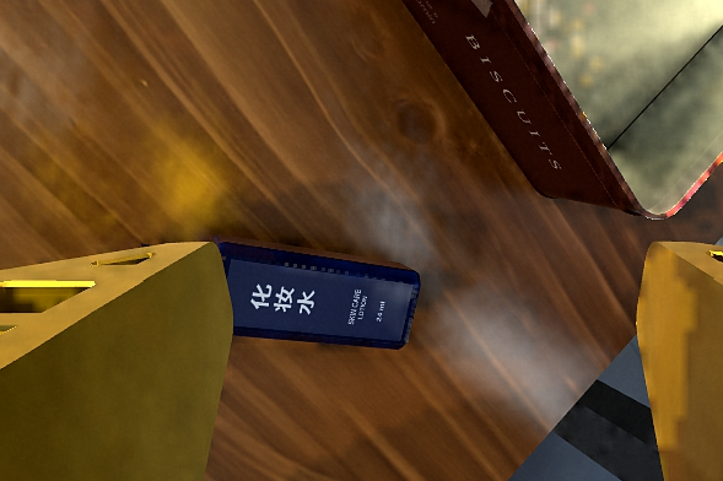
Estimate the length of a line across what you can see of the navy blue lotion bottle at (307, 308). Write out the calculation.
Physical size ≈ 3.0 cm
Edges: (303, 342), (317, 249)
Size in the image = √((317 - 303)² + (342 - 249)²) = 94 px
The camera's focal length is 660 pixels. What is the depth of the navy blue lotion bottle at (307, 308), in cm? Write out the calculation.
Depth = focal length × physical size / size in the image = 660 × 3.0 / 94 = 21.1 cm
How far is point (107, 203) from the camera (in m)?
0.194
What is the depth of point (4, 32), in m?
0.177
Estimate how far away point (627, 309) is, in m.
0.299
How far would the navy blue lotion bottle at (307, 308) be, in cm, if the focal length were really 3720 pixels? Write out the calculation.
Depth = focal length × physical size / size in the image = 3720 × 3.0 / 94 = 118.7 cm
